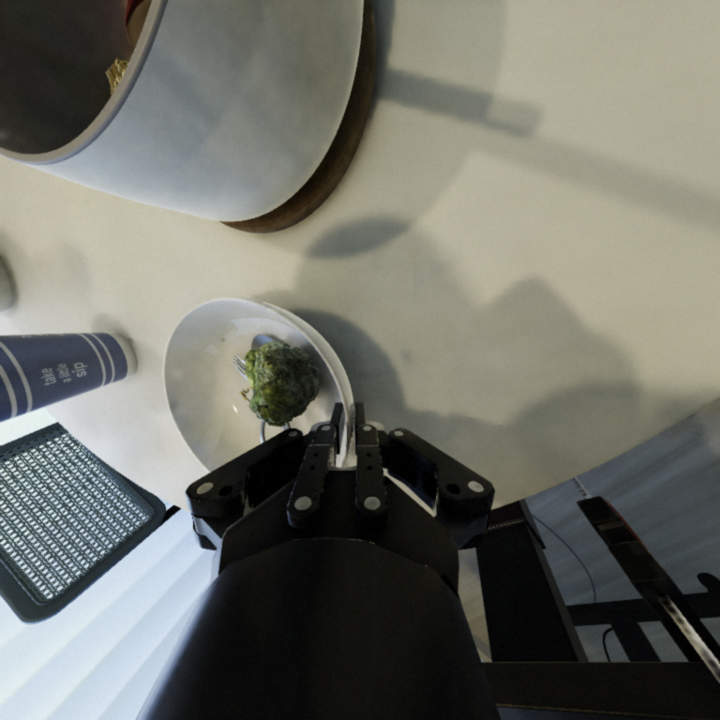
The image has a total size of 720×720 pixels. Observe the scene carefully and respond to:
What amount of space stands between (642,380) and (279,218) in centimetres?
27.4

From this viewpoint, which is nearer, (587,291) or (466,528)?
(466,528)

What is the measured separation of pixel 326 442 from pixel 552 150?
0.210 metres

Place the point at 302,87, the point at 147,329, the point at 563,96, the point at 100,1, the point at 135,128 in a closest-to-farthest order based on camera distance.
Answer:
the point at 135,128, the point at 302,87, the point at 563,96, the point at 100,1, the point at 147,329

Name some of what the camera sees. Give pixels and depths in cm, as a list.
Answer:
- green broccoli (289, 388): 16.6 cm
- blue cup (28, 389): 21.7 cm
- chair (19, 592): 49.8 cm

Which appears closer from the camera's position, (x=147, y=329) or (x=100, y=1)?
(x=100, y=1)

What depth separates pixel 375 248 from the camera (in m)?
0.177

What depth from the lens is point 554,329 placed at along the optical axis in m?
0.155

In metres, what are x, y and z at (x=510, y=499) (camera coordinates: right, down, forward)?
(0.124, 0.115, 0.192)

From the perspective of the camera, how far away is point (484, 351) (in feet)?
0.561

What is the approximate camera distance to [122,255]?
264 millimetres

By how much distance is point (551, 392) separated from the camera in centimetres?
16.4

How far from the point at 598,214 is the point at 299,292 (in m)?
0.206

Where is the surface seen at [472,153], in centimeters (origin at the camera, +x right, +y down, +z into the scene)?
(7.1, -12.9, 14.6)

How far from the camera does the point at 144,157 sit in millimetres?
94

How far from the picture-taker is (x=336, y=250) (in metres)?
0.187

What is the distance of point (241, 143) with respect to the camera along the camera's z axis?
105 mm

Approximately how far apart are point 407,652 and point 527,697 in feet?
0.662
